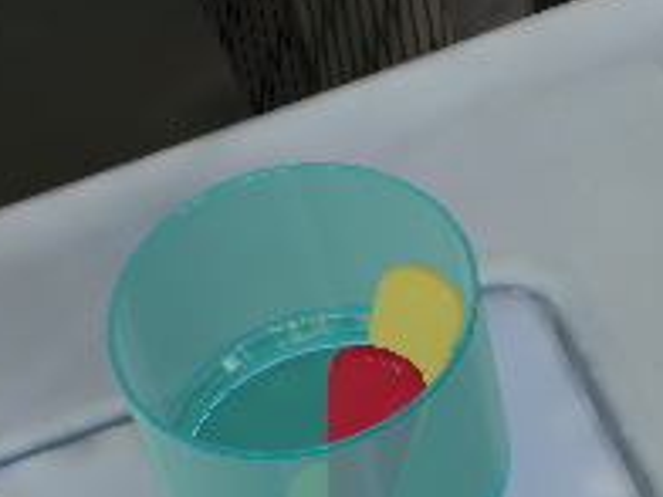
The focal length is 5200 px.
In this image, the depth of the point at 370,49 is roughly 1.84 metres.
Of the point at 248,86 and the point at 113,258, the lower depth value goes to the point at 113,258.
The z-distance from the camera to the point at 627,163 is 1.39 metres.
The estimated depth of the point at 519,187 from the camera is 1.39 metres.
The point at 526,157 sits 1.39 metres from the camera.
